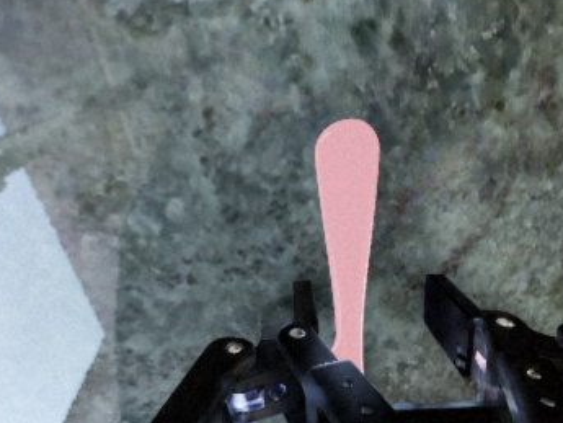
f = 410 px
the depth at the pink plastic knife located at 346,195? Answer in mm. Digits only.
147
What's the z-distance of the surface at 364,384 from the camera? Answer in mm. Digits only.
90
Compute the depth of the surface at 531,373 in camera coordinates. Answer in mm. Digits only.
93
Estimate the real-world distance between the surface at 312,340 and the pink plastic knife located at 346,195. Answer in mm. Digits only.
54
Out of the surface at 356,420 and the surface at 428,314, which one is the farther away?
surface at 428,314
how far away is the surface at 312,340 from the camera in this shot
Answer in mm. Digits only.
116
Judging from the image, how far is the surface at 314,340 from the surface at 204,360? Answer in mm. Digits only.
31
